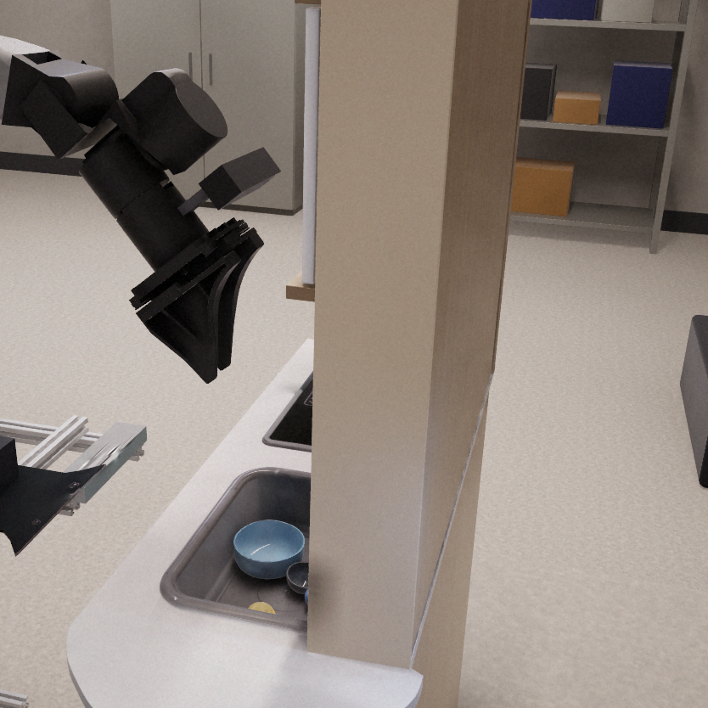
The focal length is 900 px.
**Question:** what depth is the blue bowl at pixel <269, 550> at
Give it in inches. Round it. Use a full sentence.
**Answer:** Measured from the camera, the blue bowl at pixel <269, 550> is 37 in away.

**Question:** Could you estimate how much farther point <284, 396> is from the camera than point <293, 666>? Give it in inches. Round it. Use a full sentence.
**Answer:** The front-to-back separation from point <293, 666> back to point <284, 396> is 17 in.

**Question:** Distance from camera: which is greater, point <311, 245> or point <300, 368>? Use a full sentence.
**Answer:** Of point <311, 245> and point <300, 368>, the more remote from the camera is point <300, 368>.

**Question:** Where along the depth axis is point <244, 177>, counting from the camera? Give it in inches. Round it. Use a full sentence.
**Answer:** The distance between the lens and point <244, 177> is 27 in.

